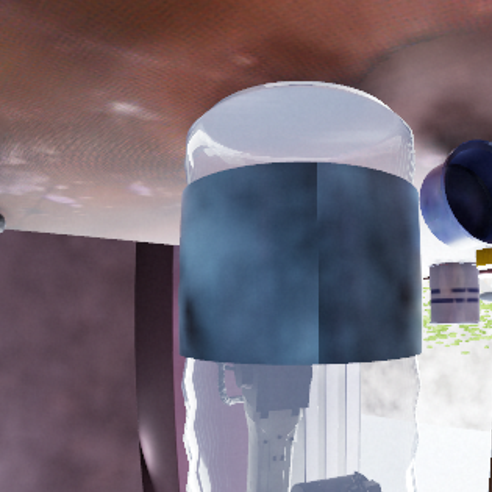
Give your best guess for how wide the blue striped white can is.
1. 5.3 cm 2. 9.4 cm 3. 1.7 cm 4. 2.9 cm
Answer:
1.
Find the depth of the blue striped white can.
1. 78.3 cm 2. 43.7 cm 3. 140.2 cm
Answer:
2.
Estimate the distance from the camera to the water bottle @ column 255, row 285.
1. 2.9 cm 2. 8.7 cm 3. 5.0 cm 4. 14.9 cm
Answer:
2.
